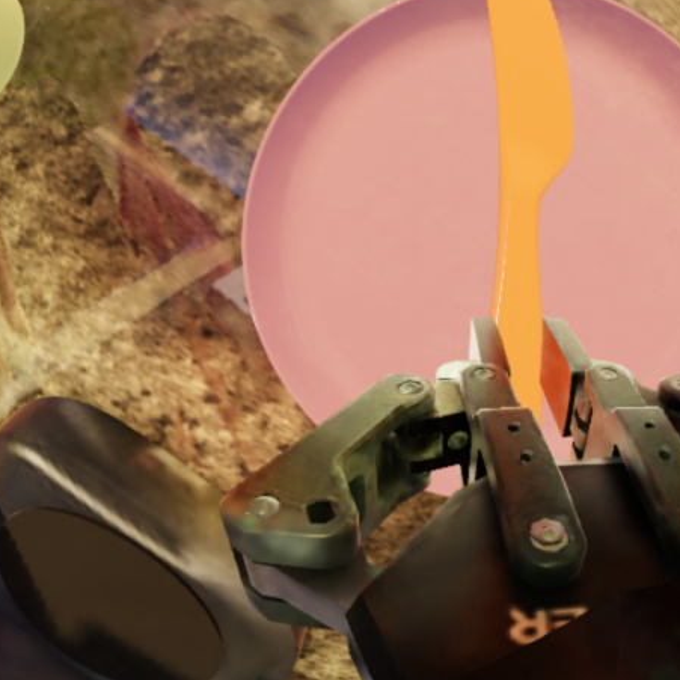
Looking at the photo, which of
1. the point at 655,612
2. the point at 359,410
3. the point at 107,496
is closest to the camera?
the point at 655,612

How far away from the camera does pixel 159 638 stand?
23.4cm

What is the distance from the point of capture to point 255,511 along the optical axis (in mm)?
85

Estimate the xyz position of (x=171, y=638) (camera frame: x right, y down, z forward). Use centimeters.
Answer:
(-8.9, 14.8, 23.3)

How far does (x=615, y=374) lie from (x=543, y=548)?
6.7 cm

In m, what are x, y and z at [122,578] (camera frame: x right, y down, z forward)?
(-0.105, 0.109, 0.222)

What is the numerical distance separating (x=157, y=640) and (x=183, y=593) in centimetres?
4.7

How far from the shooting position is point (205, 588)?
0.220 metres

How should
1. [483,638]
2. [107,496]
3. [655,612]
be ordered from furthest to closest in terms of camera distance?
[107,496] > [483,638] > [655,612]

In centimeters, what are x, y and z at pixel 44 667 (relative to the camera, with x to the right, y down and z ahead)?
(-18.7, 19.3, 25.1)

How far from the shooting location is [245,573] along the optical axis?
0.313 feet

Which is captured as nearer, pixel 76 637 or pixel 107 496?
pixel 107 496

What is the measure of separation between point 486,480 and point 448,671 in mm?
43

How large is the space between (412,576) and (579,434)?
73 mm

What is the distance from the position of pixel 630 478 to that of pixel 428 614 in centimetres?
4.6

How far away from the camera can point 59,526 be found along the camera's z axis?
8.54 inches

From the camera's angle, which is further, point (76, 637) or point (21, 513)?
point (76, 637)

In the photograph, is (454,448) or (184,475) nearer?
(454,448)

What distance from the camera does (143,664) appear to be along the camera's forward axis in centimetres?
24.5

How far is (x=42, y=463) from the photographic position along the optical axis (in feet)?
0.687

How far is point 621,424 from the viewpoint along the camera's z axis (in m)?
0.092

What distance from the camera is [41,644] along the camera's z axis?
0.262m
